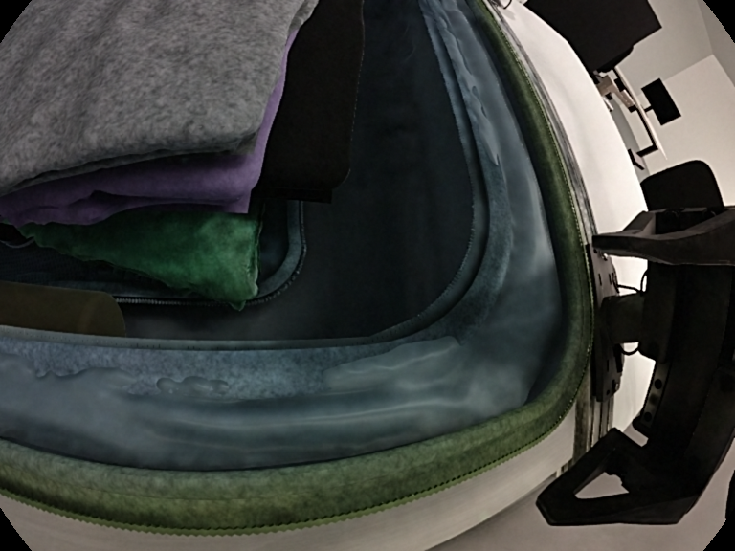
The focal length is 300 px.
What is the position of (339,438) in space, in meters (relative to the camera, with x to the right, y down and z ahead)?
(-0.007, 0.040, 0.065)

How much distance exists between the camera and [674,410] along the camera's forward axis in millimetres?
76

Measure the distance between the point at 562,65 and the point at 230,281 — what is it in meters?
0.862

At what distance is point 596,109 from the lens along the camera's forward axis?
54.2cm

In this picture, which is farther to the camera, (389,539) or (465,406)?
(389,539)

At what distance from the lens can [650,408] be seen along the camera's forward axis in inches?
3.84

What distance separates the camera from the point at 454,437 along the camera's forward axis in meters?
0.069

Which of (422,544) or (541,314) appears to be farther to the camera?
(422,544)

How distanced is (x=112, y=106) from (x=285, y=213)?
4.93 inches

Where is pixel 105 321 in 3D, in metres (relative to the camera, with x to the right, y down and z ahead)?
(-0.106, 0.019, 0.088)

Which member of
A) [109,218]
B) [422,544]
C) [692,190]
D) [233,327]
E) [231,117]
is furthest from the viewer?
[692,190]

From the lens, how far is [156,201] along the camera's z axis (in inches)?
3.21

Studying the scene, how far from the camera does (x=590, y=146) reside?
0.418m

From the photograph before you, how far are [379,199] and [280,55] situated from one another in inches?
5.53

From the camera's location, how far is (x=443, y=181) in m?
0.193

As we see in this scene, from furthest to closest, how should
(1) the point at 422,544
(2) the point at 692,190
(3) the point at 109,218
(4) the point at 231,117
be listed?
(2) the point at 692,190, (1) the point at 422,544, (3) the point at 109,218, (4) the point at 231,117

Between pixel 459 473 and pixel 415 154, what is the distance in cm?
21.0

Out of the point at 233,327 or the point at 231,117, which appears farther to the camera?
the point at 233,327

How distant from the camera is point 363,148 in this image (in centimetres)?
20.7

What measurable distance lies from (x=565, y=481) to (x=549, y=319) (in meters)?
0.068

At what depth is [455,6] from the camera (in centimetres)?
14.3

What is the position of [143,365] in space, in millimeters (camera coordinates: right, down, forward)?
(-52, 21, 54)

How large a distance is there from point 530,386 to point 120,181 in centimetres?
15.9
